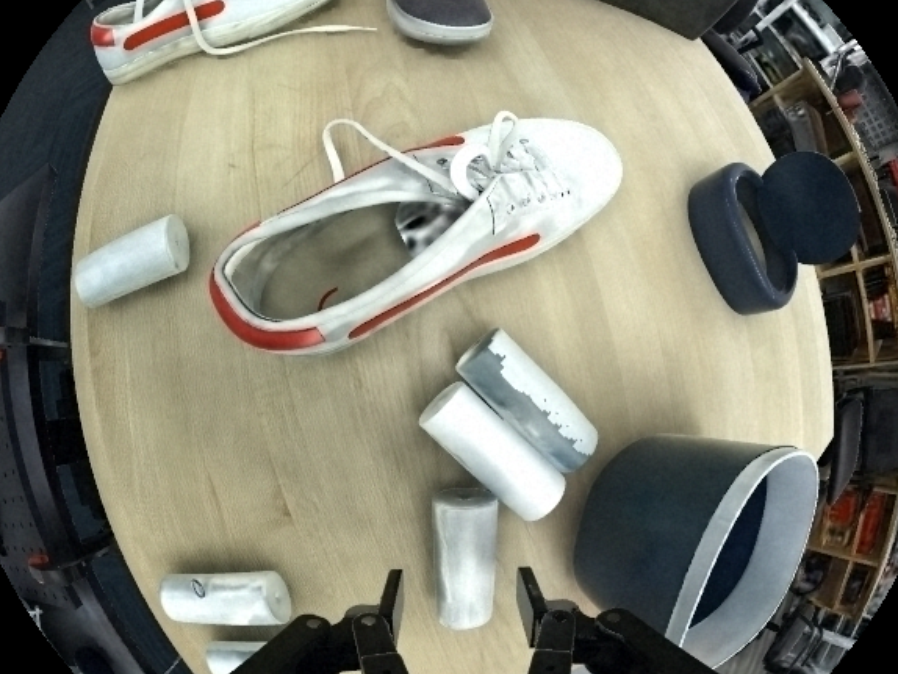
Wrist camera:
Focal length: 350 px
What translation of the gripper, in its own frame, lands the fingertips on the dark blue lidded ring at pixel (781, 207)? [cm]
right: 31.0 cm, then up: 24.8 cm, then forward: 4.7 cm

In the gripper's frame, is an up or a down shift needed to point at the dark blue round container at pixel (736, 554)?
down

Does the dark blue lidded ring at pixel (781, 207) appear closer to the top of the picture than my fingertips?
yes

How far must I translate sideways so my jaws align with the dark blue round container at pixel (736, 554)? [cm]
right: 20.5 cm

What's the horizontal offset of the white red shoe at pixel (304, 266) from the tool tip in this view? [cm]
left: 7.8 cm

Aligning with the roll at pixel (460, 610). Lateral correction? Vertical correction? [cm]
left: 0.0 cm, then down: 2.5 cm

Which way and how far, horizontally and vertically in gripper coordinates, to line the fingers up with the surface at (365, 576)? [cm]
left: 5.4 cm, then down: 1.8 cm

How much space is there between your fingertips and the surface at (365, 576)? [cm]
around 6.4 cm

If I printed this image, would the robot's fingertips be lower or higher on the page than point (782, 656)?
higher

